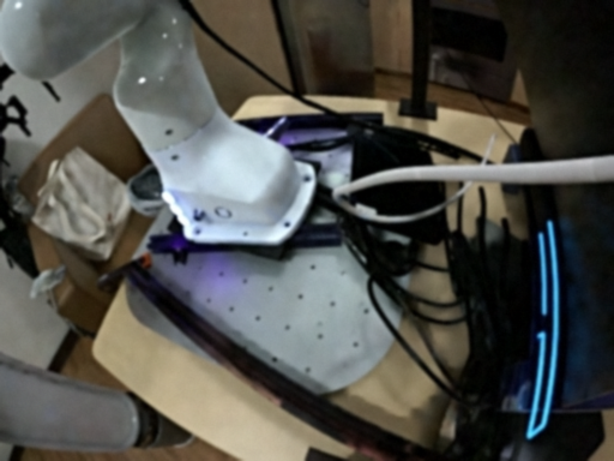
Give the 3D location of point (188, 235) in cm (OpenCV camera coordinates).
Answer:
(-16.9, 0.8, 38.1)

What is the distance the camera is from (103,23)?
0.144 m

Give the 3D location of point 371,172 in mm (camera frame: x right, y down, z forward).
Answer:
(87, -79, 373)

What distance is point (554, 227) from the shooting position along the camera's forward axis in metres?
0.216

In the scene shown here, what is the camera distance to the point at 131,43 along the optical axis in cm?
22.7

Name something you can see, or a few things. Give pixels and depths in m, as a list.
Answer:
- cream tote bag (89,193): 0.784 m

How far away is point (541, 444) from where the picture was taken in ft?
0.574

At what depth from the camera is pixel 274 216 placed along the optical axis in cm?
35.1

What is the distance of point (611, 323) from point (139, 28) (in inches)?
16.72

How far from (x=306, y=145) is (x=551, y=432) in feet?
1.755

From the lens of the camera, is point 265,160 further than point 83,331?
No

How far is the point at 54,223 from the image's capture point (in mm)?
700

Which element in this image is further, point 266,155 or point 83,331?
point 83,331

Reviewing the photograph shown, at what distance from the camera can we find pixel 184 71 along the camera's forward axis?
24.0 centimetres

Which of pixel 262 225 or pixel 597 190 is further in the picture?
pixel 262 225

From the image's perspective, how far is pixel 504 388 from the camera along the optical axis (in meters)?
0.213

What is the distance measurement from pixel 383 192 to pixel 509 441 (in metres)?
0.347

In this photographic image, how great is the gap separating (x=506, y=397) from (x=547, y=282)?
4.85 inches
